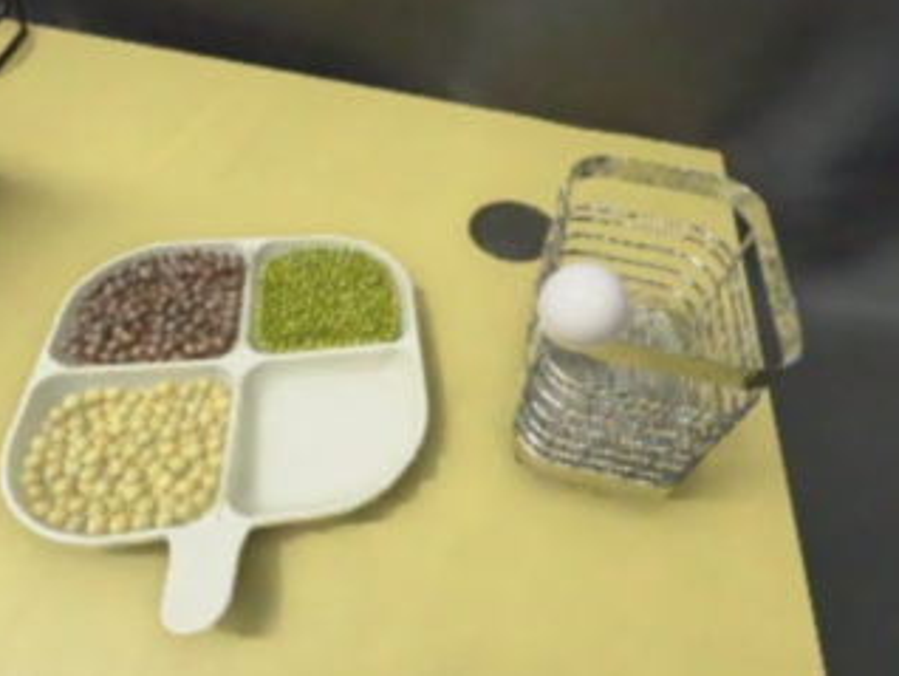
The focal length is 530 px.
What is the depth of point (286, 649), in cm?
18.8
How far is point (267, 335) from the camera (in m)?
0.26
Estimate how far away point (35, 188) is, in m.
0.33
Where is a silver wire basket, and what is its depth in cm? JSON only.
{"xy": [617, 414], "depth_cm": 25.6}
